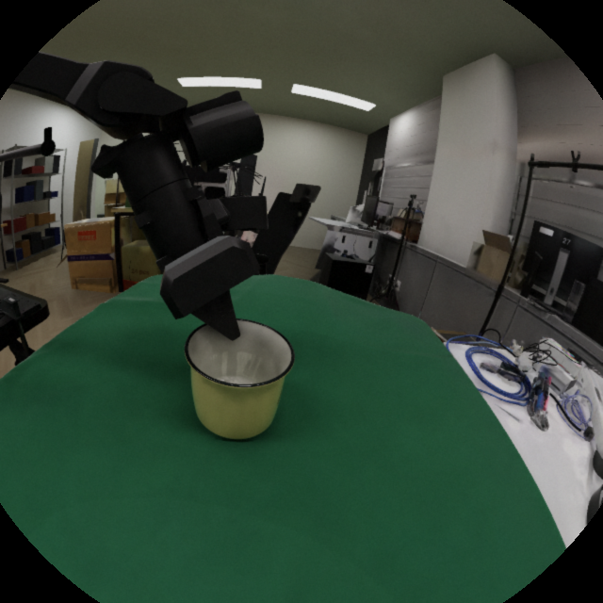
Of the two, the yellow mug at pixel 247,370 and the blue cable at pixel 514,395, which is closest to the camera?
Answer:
the yellow mug
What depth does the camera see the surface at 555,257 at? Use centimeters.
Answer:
95.4 cm
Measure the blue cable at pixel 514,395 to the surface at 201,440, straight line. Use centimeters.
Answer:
53.1 cm
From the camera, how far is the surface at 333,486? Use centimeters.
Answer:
17.6 cm
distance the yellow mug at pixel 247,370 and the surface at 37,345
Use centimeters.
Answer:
192.7 cm
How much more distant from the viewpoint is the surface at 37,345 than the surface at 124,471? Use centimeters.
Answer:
86.8 cm
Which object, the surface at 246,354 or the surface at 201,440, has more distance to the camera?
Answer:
the surface at 246,354
